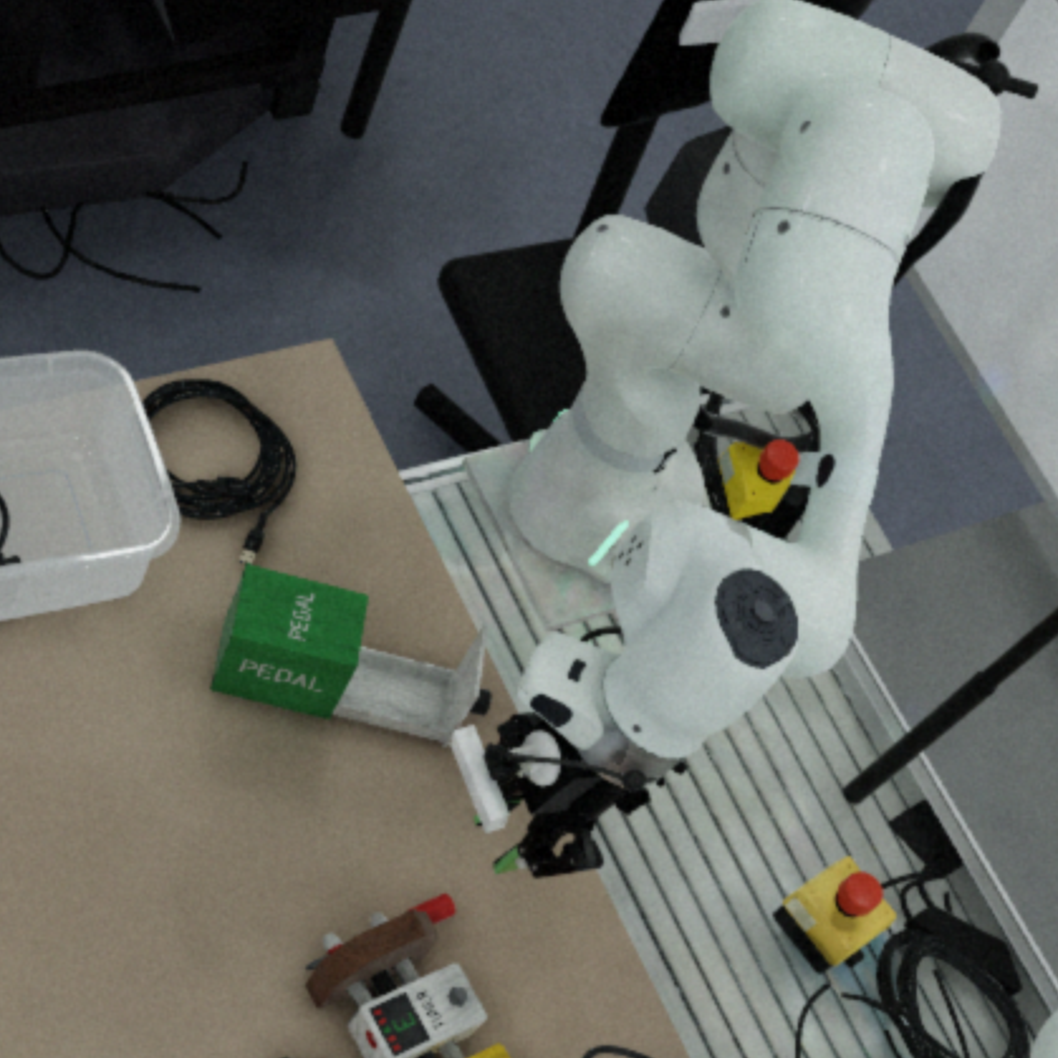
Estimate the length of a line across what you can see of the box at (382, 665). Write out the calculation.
Physical size: about 25.2 cm
Opposite edges: (222, 625), (489, 692)
Size in pixels = sqrt((489 - 222)^2 + (692 - 625)^2) = 275 px
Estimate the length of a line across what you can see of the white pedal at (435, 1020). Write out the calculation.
Physical size: about 10.5 cm
Opposite edges: (363, 1057), (478, 999)
Size in pixels = sqrt((478 - 363)^2 + (1057 - 999)^2) = 129 px
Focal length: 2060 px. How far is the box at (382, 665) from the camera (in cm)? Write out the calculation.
Distance from the camera = focal length * physical size / size in pixels = 2060 * 25.2 / 275 = 188.8 cm
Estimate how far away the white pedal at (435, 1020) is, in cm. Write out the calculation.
Distance from the camera = focal length * physical size / size in pixels = 2060 * 10.5 / 129 = 167.7 cm
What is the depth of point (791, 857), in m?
2.07
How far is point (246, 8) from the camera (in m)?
2.92
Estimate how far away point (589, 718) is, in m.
1.47
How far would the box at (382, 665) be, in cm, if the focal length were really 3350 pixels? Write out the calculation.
Distance from the camera = focal length * physical size / size in pixels = 3350 * 25.2 / 275 = 307.0 cm
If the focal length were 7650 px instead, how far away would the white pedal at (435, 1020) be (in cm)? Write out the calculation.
Distance from the camera = focal length * physical size / size in pixels = 7650 * 10.5 / 129 = 622.7 cm
